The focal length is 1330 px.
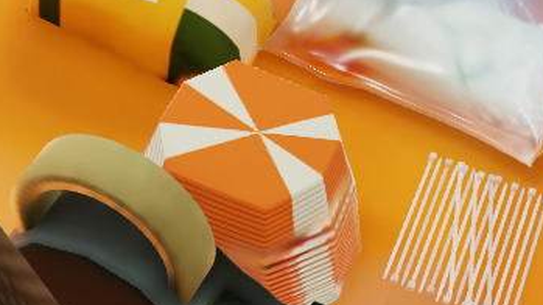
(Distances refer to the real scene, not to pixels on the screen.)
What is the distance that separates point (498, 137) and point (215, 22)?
0.184m

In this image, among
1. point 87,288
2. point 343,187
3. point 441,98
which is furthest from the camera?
point 441,98

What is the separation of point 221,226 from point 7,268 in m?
0.135

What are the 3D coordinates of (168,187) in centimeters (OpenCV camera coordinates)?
(-4.8, 1.6, 62.1)

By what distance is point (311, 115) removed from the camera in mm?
695

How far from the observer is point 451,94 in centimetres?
80.9

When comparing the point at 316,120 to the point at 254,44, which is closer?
the point at 316,120

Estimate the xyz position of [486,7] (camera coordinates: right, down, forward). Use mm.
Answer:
(135, -91, 831)

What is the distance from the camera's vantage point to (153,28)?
804mm

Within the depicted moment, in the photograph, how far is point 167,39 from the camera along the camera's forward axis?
2.633 feet

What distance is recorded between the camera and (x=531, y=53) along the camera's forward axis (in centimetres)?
82.0

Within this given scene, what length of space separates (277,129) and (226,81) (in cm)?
4.2

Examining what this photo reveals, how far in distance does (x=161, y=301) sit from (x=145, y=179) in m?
0.062

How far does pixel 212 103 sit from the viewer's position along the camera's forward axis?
695 mm

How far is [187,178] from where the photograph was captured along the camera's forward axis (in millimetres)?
662

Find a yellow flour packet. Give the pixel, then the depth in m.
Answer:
[173, 35], 0.801 m

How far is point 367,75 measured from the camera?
2.707ft
